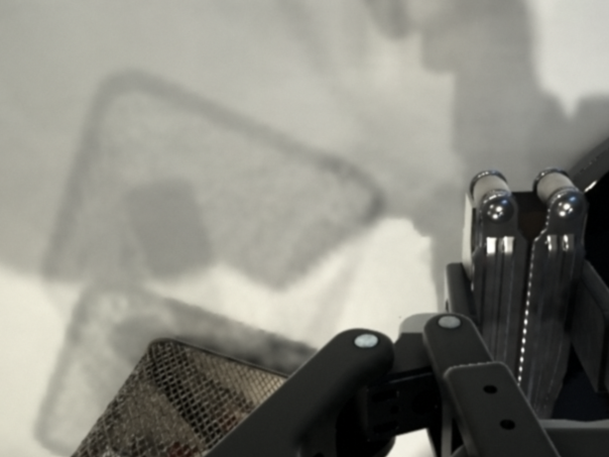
Give me the range from the camera to point (424, 146). Answer in metres.
Approximately 0.189 meters.
What distance is point (110, 192) from the camera at (metres)?
Approximately 0.212 meters.
Next, the distance between point (388, 185) and point (521, 170). Answer in metres.
Approximately 0.049 meters.
how far between point (110, 192) and point (472, 231)
Answer in metres.
Approximately 0.132 meters.
I'd like to know the distance between point (424, 146) and point (505, 22). Answer in metres.
Approximately 0.049 meters.
